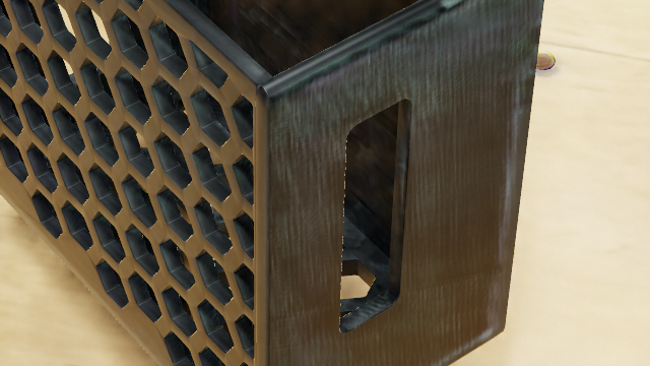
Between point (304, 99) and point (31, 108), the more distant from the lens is point (31, 108).
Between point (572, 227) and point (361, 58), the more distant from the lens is point (572, 227).
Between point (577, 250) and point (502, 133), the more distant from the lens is point (577, 250).
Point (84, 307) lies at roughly 62.6 cm from the camera.
